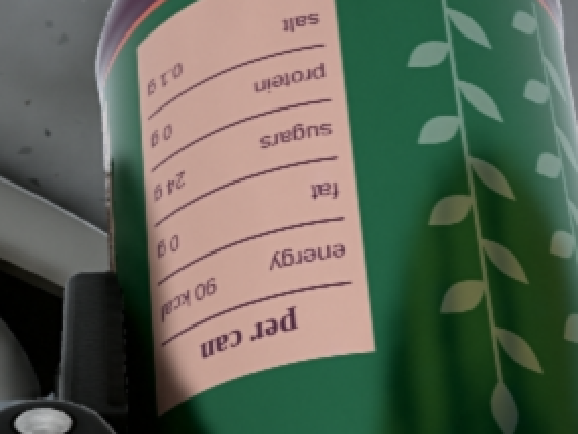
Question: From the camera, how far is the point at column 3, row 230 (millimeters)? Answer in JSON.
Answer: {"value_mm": 239}

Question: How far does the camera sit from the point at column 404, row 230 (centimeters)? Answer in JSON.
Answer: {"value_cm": 14.0}

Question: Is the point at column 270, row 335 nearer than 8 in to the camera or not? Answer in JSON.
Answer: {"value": true}

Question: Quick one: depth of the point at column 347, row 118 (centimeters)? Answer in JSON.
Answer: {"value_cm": 14.7}

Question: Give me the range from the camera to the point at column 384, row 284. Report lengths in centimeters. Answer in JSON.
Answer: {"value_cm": 13.7}

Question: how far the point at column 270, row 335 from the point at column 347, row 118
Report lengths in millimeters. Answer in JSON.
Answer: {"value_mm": 25}

